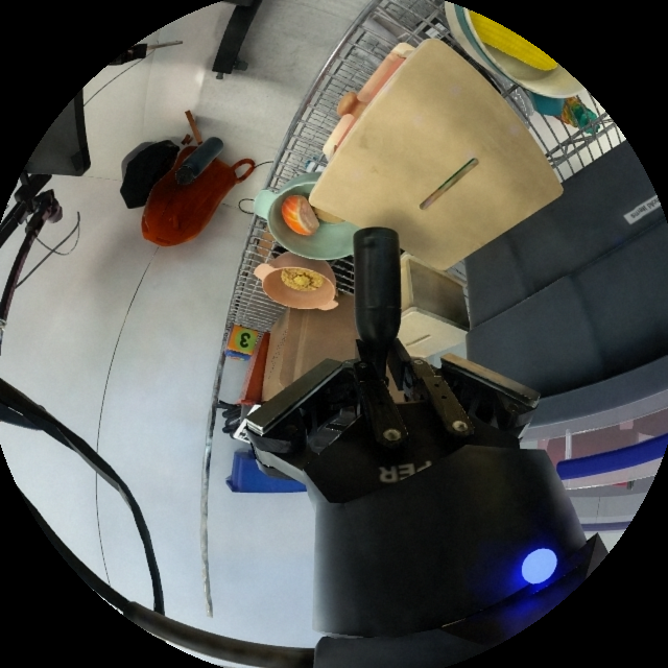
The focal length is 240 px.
How far is the wooden drawer box near (x=385, y=156) from me, looking through this camera (meters)? Format: JSON Answer: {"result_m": 0.122}
Which is at less depth: the black bottle near (x=368, y=266) or the orange-red bag near (x=171, y=210)? Format: JSON Answer: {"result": "black bottle"}
Work out how far the clear bin near (x=577, y=424) is from the camera's viewpoint. Answer in meters. Format: JSON Answer: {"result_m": 0.104}
